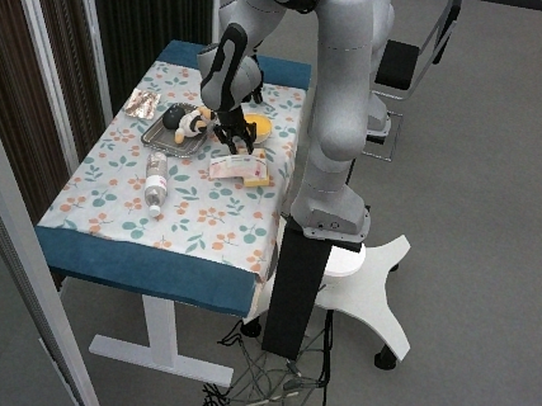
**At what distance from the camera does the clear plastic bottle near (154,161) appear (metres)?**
The camera is 1.35 meters from the clear plastic bottle near (154,161).

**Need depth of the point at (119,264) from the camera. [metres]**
Close to 1.16 meters.

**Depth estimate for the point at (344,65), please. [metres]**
Estimated at 0.95 meters.

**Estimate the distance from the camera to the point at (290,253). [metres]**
1.38 meters, roughly.

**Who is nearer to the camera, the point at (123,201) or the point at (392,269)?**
The point at (123,201) is closer.

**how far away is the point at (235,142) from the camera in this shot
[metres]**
The camera is 1.54 meters from the point at (235,142).

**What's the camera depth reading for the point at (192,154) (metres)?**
Around 1.45 meters.

